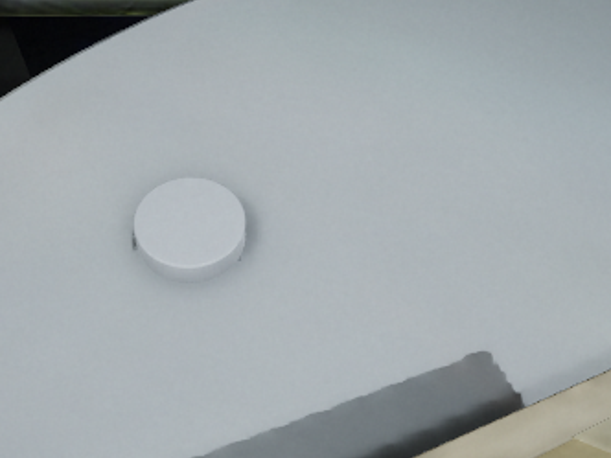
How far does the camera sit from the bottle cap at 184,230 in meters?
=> 0.186
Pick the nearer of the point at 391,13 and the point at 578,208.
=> point at 578,208
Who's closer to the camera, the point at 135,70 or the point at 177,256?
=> point at 177,256
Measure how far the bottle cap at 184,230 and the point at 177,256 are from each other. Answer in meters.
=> 0.011
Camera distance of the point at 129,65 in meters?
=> 0.249
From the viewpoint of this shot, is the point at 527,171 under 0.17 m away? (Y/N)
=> N.
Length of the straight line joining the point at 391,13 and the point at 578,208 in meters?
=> 0.145
